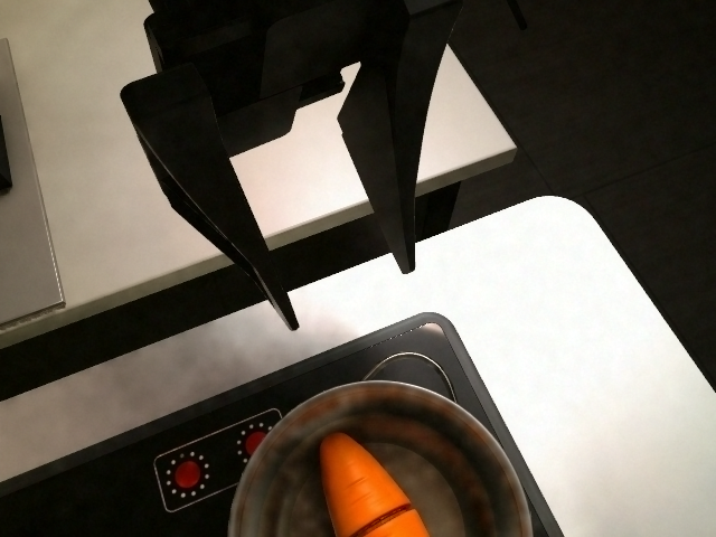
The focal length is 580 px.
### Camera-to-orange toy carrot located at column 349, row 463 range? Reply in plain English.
Around 10.2 inches.

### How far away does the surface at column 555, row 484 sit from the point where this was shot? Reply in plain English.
The surface at column 555, row 484 sits about 11.4 inches away.

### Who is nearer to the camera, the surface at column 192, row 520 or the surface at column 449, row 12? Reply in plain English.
That's the surface at column 449, row 12.

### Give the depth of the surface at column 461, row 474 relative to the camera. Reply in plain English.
The surface at column 461, row 474 sits about 11.2 inches away.

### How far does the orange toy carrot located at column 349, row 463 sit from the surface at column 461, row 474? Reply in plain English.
Just about 2.5 inches.

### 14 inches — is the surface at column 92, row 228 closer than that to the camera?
nope

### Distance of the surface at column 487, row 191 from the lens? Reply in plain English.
40.3 inches from the camera.

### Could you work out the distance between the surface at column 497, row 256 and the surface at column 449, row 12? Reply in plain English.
Roughly 7.5 inches in a straight line.

